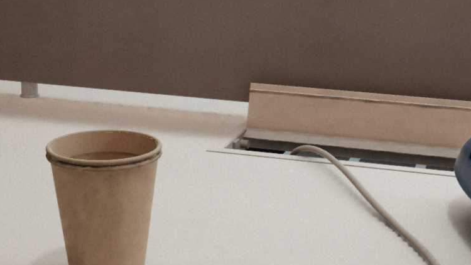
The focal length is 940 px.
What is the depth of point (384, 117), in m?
1.078
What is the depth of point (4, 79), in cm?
123.0
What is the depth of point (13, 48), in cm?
121.5
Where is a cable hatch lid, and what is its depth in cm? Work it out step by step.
Pixel: (346, 111)
Endpoints: (406, 153), (411, 96)
Apparent span = sqrt((411 - 406)^2 + (153 - 96)^2) = 57 px
True span: about 6.6 cm
Depth = focal length * true span / apparent span = 940 * 6.6 / 57 = 108.8 cm
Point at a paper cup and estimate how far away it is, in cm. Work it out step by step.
Pixel: (92, 209)
Endpoints: (59, 211), (151, 211)
Apparent span = 151 - 59 = 92 px
True span: about 6.5 cm
Depth = focal length * true span / apparent span = 940 * 6.5 / 92 = 66.4 cm
